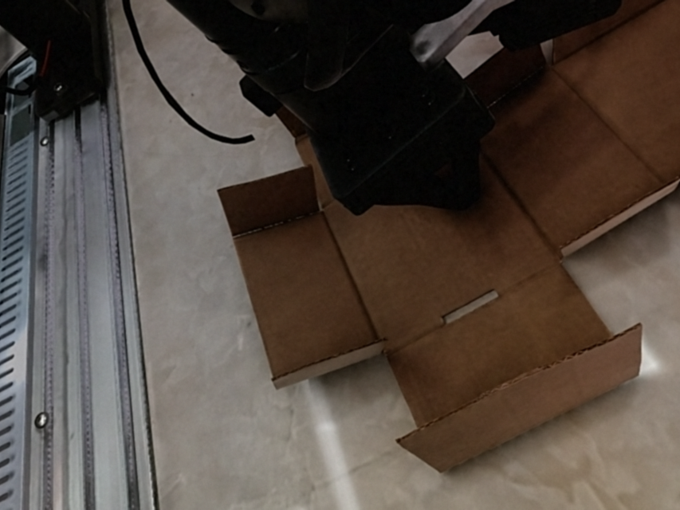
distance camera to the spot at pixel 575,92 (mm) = 290
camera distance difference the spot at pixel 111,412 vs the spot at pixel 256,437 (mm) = 49
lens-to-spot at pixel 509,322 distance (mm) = 260
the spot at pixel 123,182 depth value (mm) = 441
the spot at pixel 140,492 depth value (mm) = 307
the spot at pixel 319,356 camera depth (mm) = 281
